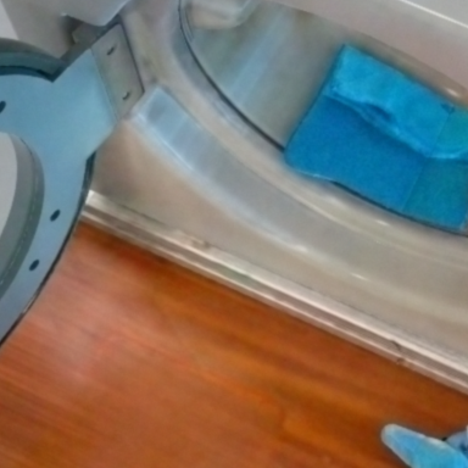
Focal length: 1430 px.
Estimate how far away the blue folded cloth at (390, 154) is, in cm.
84.2
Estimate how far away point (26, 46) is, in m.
0.632
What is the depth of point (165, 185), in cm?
80.3
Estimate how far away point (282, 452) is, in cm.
84.3
